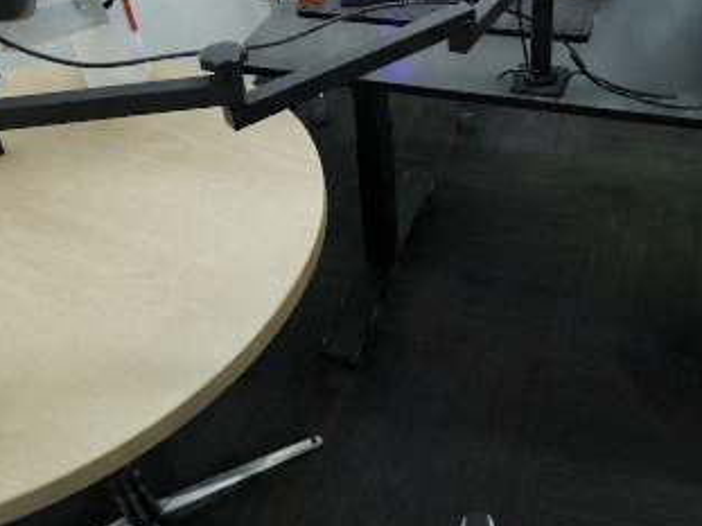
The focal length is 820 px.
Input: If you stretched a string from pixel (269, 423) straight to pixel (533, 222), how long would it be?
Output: 77cm
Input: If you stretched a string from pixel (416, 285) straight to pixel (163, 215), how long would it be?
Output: 91cm
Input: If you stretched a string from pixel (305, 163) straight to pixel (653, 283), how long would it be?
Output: 101cm
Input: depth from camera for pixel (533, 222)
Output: 189cm
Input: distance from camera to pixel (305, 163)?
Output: 100cm
